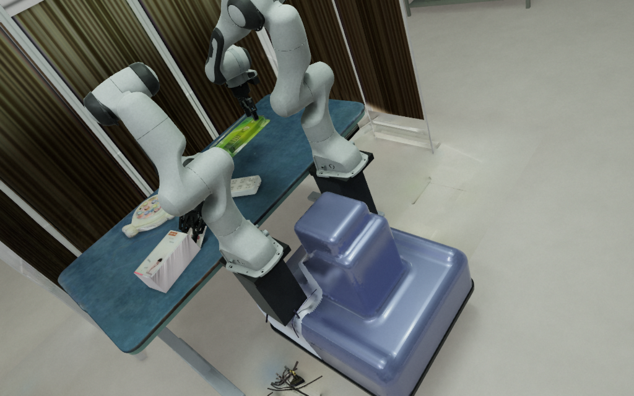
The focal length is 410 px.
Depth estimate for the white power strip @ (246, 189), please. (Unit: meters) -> 1.70 metres.
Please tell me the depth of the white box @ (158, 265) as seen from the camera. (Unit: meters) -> 1.44 metres.
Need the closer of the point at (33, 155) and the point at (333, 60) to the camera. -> The point at (33, 155).
